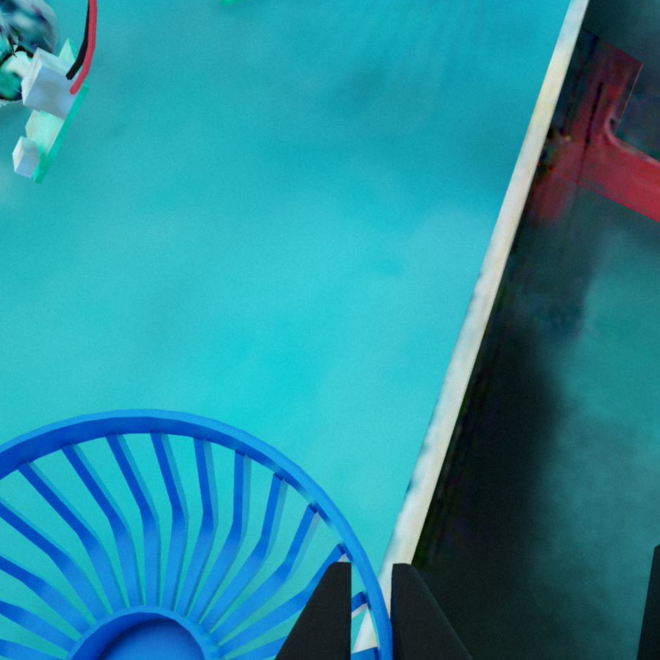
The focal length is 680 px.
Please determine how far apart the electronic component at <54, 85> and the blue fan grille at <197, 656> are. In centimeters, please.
10.4
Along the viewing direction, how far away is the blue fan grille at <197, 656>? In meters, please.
0.127
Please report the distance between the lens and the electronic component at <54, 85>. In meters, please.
0.112
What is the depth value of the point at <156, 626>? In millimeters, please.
130
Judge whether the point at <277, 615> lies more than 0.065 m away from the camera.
Yes.
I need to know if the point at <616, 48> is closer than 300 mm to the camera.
No.
